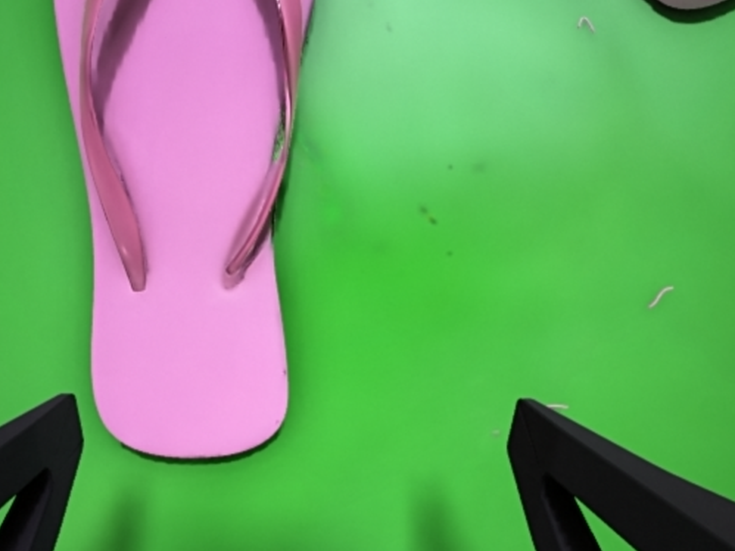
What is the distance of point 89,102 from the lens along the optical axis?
156 mm

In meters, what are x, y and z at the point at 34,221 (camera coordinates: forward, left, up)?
(0.188, 0.129, 0.021)

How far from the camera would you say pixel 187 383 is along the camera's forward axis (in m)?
0.19

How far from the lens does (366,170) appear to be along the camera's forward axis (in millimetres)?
206

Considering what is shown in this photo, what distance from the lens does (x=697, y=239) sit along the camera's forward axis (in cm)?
22.7

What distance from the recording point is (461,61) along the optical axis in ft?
0.68

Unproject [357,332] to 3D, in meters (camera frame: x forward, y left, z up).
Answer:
(0.211, 0.007, -0.021)

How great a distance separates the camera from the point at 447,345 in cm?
21.6

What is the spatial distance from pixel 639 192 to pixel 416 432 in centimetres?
12.5

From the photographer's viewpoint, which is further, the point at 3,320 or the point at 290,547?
the point at 290,547

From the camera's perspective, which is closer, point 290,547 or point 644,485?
point 644,485

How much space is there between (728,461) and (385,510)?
0.13 m

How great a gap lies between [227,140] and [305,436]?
116 millimetres

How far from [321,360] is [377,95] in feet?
0.34

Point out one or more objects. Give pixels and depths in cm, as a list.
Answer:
- pink flip flop [198, 83]: 18.0 cm

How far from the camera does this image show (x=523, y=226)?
21.6 cm

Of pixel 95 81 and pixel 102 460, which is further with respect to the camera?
pixel 102 460

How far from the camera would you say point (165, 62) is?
17.7 centimetres
